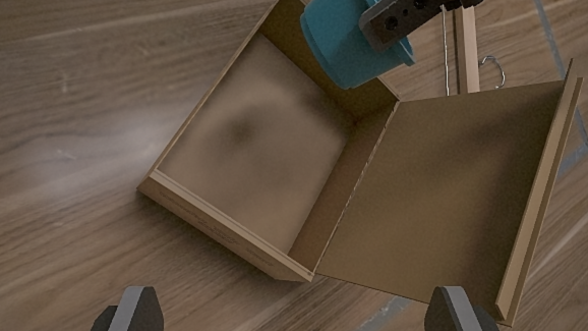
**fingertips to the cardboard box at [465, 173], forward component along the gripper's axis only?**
161 mm more.

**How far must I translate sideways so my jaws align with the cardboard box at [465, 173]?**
Best guess: 128 mm to the right.

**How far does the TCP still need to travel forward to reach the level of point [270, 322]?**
It's 140 mm.

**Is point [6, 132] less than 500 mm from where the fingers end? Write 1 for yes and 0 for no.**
1

